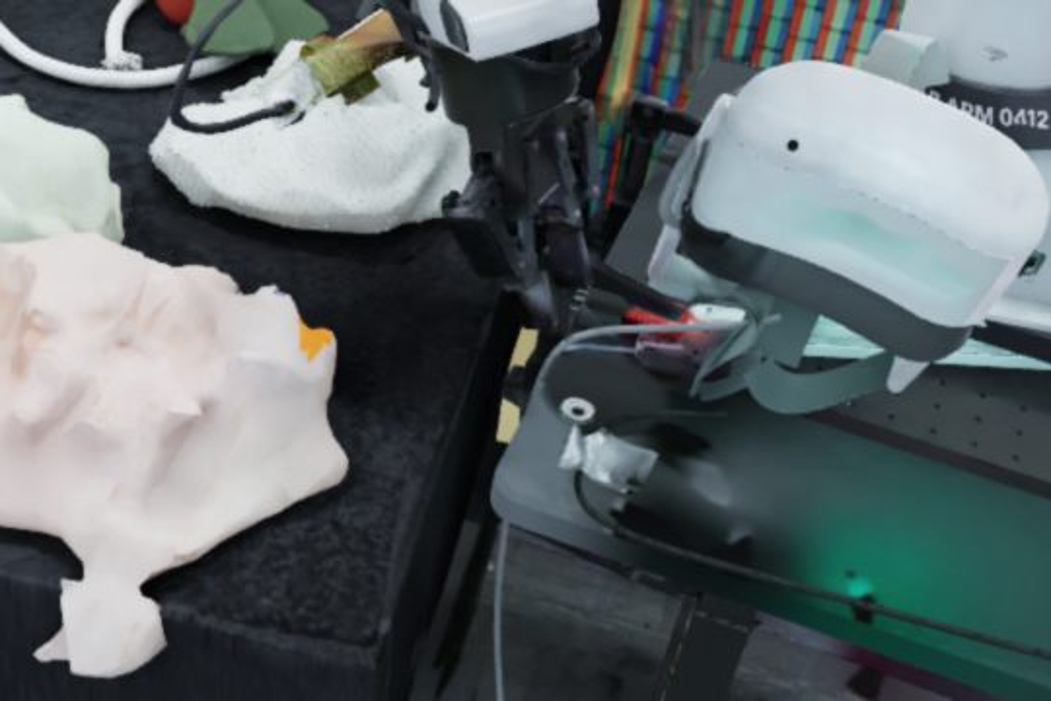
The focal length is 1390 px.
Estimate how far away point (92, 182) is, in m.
0.83
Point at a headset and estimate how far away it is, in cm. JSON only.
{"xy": [894, 189], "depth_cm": 66.9}
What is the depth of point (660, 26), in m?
1.94
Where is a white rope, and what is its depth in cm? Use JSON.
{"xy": [109, 78], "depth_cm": 100.2}
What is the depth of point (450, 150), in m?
0.90
